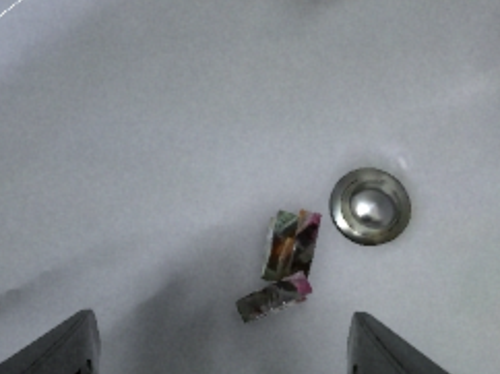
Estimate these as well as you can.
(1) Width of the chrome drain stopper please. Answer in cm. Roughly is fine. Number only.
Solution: 4
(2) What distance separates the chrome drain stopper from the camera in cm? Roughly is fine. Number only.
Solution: 28
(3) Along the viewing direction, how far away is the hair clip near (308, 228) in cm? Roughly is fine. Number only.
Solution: 28
